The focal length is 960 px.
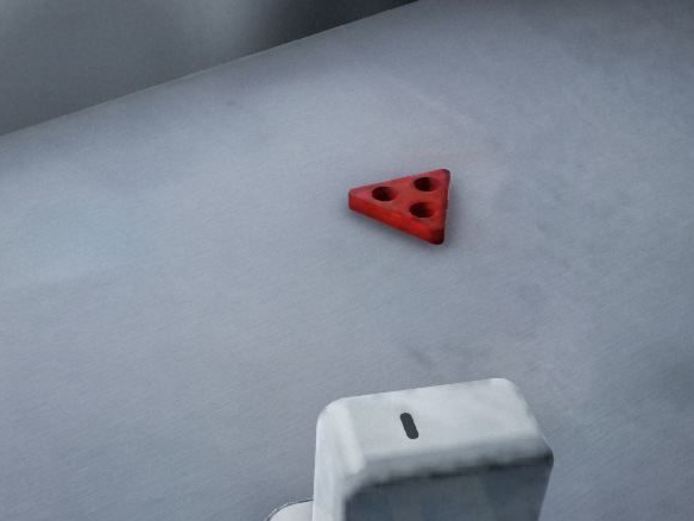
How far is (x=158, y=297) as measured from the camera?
0.413 meters

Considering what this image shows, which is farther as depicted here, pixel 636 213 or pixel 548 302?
pixel 636 213

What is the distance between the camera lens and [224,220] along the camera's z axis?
45.9cm

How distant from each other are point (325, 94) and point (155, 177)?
123 millimetres

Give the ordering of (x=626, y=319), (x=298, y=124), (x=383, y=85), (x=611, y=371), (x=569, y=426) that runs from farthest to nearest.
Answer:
(x=383, y=85)
(x=298, y=124)
(x=626, y=319)
(x=611, y=371)
(x=569, y=426)

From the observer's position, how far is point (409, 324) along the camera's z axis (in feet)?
1.308

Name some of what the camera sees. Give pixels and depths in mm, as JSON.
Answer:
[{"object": "red triangle block", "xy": [393, 199], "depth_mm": 467}, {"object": "charger", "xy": [453, 459], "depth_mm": 222}]

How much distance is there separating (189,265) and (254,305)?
0.042 metres

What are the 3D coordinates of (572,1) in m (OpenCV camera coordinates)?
(0.156, -0.179, 0.668)

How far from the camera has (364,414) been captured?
0.232 m

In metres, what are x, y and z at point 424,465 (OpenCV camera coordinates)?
(0.018, 0.047, 0.220)

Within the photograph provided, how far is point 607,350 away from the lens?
15.18 inches

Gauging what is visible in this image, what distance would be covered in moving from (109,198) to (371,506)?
294 mm

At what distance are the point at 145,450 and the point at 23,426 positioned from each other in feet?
0.158

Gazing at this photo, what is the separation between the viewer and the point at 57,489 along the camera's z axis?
1.086ft

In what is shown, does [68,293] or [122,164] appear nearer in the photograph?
[68,293]

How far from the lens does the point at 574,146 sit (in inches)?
20.17

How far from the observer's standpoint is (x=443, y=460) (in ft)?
0.727
